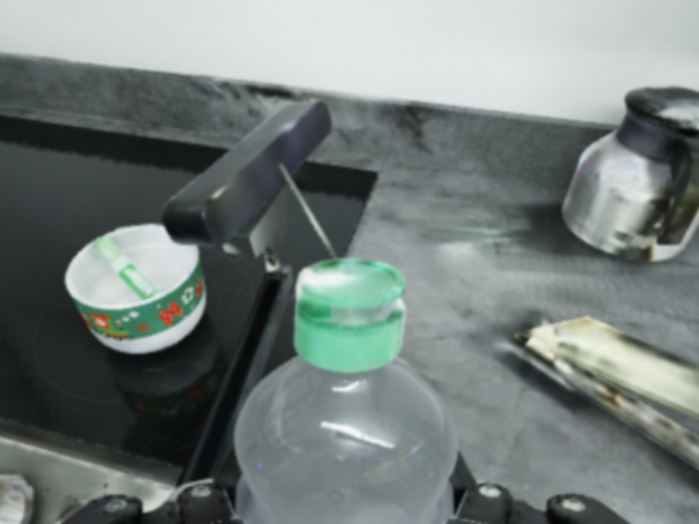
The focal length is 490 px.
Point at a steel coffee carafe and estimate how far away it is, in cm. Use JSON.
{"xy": [652, 159], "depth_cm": 58.5}
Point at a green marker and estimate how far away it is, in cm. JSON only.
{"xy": [135, 281], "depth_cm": 49.2}
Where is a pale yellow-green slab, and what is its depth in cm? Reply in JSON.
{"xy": [633, 364], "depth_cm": 49.3}
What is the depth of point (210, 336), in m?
0.526
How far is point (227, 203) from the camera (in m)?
0.297
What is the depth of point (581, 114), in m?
0.724
